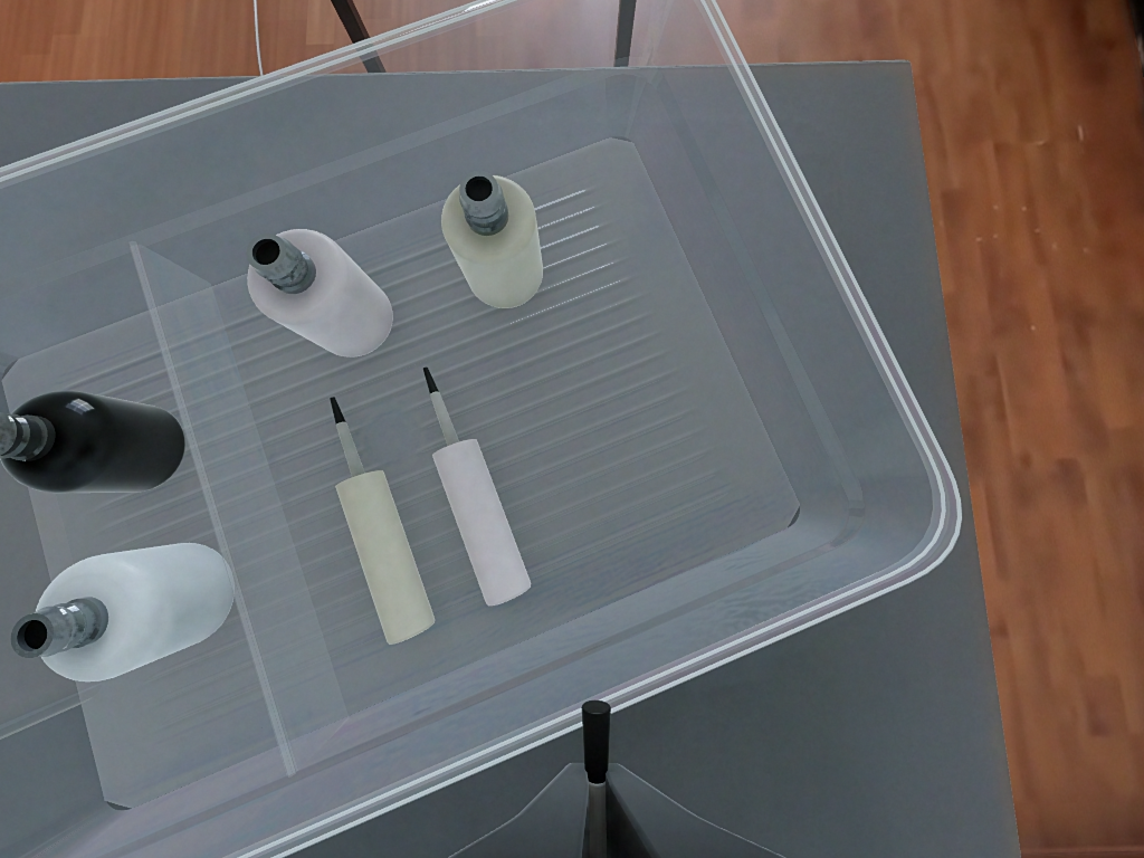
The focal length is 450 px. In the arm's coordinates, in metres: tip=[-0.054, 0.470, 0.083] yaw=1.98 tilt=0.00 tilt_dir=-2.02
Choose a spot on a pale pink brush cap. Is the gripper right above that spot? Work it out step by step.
Pale pink brush cap: pixel (491, 536)
Spot straight below the gripper: (588, 721)
Offset right in the picture ≈ -0.031 m
Offset up in the picture ≈ 0.035 m
Picture right, in the arm's axes = (cos(yaw), sin(yaw)) = (cos(1.98), sin(1.98)) = (-0.398, 0.917)
Picture up, in the arm's axes = (-sin(yaw), cos(yaw)) = (-0.917, -0.398)
Move = offset right × picture right + offset up × picture up = -0.031 × (-0.398, 0.917) + 0.035 × (-0.917, -0.398) = (-0.020, -0.042) m
New position = tip + move = (-0.054, 0.470) + (-0.020, -0.042) = (-0.074, 0.428) m
Length of the move = √((-0.020)² + (-0.042)²) = 0.047 m
Lined up (within 0.02 m)? 0.047 ≥ 0.02, so no
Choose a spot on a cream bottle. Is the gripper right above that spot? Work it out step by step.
Cream bottle: pixel (501, 225)
Spot straight below the gripper: (588, 721)
Offset right in the picture ≈ -0.026 m
Offset up in the picture ≈ 0.129 m
Picture right, in the arm's axes = (cos(yaw), sin(yaw)) = (cos(1.98), sin(1.98)) = (-0.398, 0.917)
Picture up, in the arm's axes = (-sin(yaw), cos(yaw)) = (-0.917, -0.398)
Move = offset right × picture right + offset up × picture up = -0.026 × (-0.398, 0.917) + 0.129 × (-0.917, -0.398) = (-0.108, -0.075) m
New position = tip + move = (-0.054, 0.470) + (-0.108, -0.075) = (-0.162, 0.395) m
Length of the move = √((-0.108)² + (-0.075)²) = 0.131 m
Lined up (within 0.02 m)? 0.131 ≥ 0.02, so no
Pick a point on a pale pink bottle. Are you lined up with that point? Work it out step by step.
Pale pink bottle: pixel (296, 277)
Spot straight below the gripper: (588, 721)
Offset right in the picture ≈ -0.084 m
Offset up in the picture ≈ 0.111 m
Picture right, in the arm's axes = (cos(yaw), sin(yaw)) = (cos(1.98), sin(1.98)) = (-0.398, 0.917)
Picture up, in the arm's axes = (-sin(yaw), cos(yaw)) = (-0.917, -0.398)
Move = offset right × picture right + offset up × picture up = -0.084 × (-0.398, 0.917) + 0.111 × (-0.917, -0.398) = (-0.068, -0.121) m
New position = tip + move = (-0.054, 0.470) + (-0.068, -0.121) = (-0.122, 0.349) m
Length of the move = √((-0.068)² + (-0.121)²) = 0.139 m
Lined up (within 0.02 m)? 0.139 ≥ 0.02, so no
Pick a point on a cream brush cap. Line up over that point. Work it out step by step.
Cream brush cap: pixel (377, 554)
Spot straight below the gripper: (588, 721)
Offset right in the picture ≈ -0.067 m
Offset up in the picture ≈ 0.030 m
Picture right, in the arm's axes = (cos(yaw), sin(yaw)) = (cos(1.98), sin(1.98)) = (-0.398, 0.917)
Picture up, in the arm's axes = (-sin(yaw), cos(yaw)) = (-0.917, -0.398)
Move = offset right × picture right + offset up × picture up = -0.067 × (-0.398, 0.917) + 0.030 × (-0.917, -0.398) = (-0.001, -0.073) m
New position = tip + move = (-0.054, 0.470) + (-0.001, -0.073) = (-0.055, 0.397) m
Length of the move = √((-0.001)² + (-0.073)²) = 0.073 m
Lined up before moving (within 0.02 m)? 0.073 ≥ 0.02, so no
